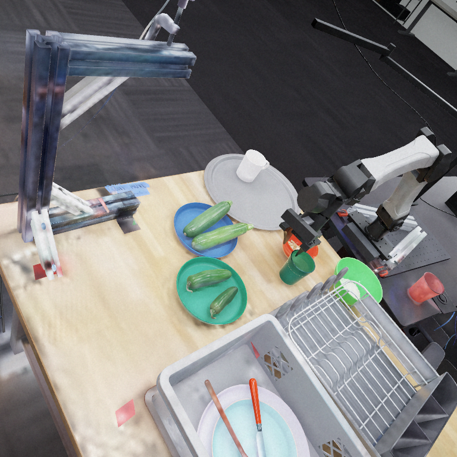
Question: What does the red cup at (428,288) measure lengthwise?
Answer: 10.3 cm

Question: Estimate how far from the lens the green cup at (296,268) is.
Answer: 103.0 cm

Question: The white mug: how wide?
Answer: 6.8 cm

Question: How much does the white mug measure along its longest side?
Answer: 10.6 cm

